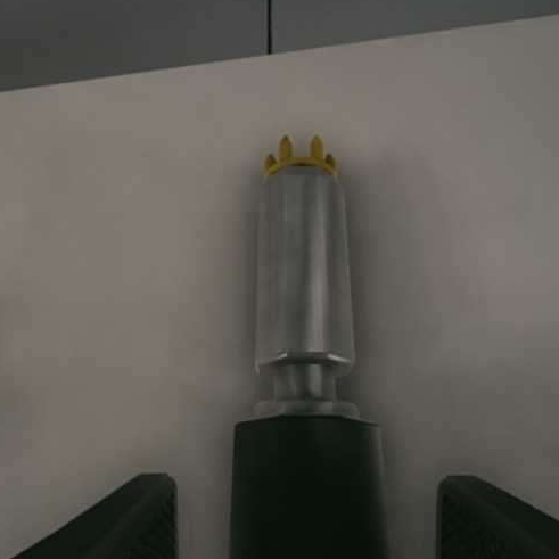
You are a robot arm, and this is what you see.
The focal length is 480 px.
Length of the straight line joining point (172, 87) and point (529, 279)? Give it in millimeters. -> Just about 114 mm.
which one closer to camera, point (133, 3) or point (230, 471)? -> Pretty sure it's point (230, 471).
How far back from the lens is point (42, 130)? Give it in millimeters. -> The camera is 135 mm from point (42, 130).
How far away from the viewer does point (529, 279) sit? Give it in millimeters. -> Its depth is about 122 mm.
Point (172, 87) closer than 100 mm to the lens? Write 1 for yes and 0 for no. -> 0
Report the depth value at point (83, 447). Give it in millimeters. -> Maybe 104 mm.
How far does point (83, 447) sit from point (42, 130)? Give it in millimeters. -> Straight line: 89 mm.
